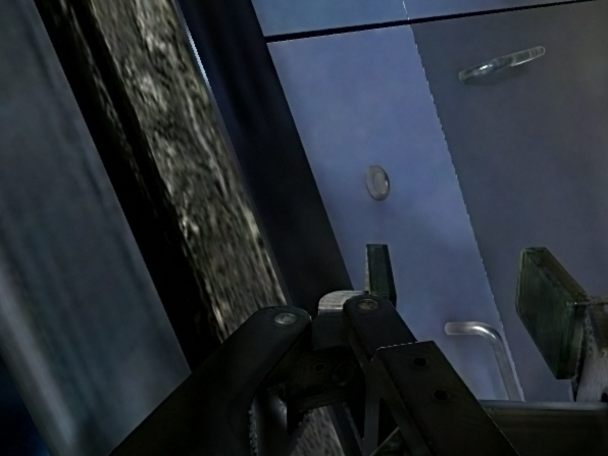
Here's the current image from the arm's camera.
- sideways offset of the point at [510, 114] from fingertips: Right 109 millimeters.
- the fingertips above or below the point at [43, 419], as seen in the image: Above.
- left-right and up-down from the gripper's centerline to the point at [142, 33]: Left 120 millimeters, then up 69 millimeters.
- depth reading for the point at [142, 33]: 226 millimeters.
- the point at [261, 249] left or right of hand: Left.
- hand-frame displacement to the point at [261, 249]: Left 68 millimeters, then down 17 millimeters, then forward 56 millimeters.
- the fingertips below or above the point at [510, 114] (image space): Below.
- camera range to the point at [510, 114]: 460 millimeters.
